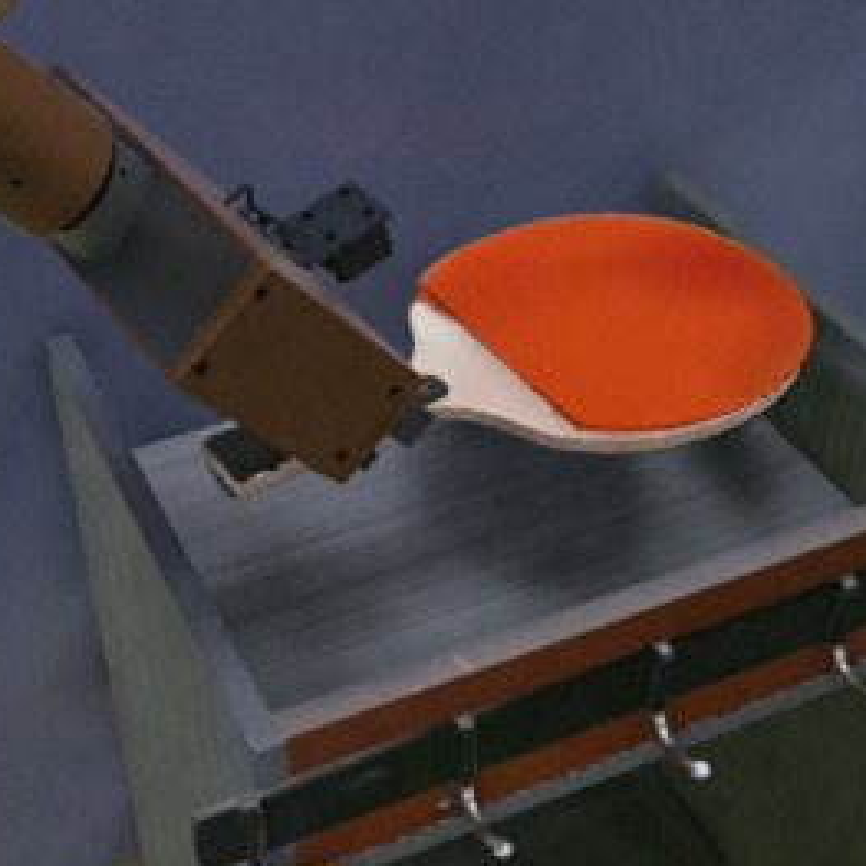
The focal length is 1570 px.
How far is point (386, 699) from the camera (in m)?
0.520
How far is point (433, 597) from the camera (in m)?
0.662
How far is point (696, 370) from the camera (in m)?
0.612
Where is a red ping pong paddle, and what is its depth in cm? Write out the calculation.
Position in the image: (564, 350)
Endpoints: (412, 334), (813, 334)
Size in the image = 813 - 412 = 401 px
Physical size ~ 16.1 cm
Distance = focal length * physical size / size in the image = 1570 * 16.1 / 401 = 63.0 cm
